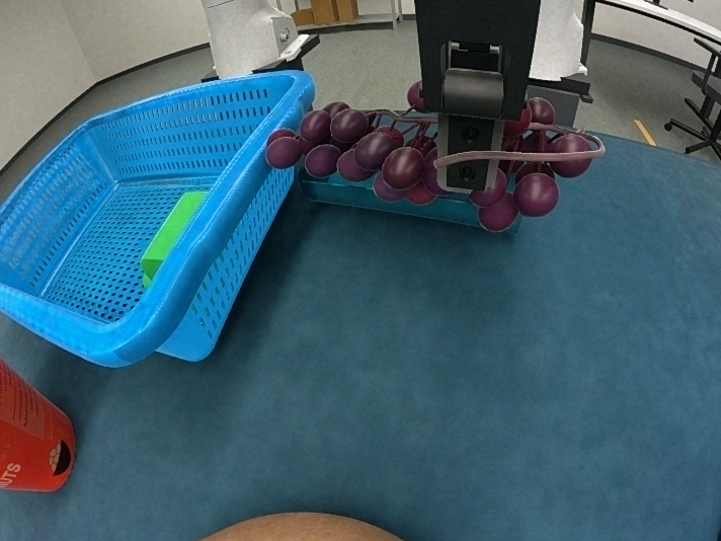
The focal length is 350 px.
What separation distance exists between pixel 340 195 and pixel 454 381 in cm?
16.0

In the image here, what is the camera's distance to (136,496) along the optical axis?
165 millimetres

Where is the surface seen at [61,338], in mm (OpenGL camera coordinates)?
(-142, -32, -123)

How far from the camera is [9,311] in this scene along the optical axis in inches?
5.51

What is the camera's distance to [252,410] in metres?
0.199

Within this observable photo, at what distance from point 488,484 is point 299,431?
0.363 ft

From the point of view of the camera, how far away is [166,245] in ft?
0.652

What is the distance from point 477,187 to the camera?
0.118 m

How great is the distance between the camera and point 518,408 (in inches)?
6.99

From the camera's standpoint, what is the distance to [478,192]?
12.5cm

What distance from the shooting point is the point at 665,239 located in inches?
9.04

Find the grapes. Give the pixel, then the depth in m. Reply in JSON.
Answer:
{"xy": [353, 140], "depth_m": 0.154}

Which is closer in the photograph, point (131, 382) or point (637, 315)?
point (637, 315)

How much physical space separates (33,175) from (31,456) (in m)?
0.312

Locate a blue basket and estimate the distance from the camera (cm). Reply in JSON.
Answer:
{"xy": [224, 215], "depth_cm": 15.9}

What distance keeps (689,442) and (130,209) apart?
1.817ft

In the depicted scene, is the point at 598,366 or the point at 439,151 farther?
the point at 598,366

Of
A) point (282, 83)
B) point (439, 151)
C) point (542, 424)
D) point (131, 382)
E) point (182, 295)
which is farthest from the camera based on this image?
point (282, 83)

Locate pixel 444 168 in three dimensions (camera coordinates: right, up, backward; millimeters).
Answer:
(30, 37, -123)
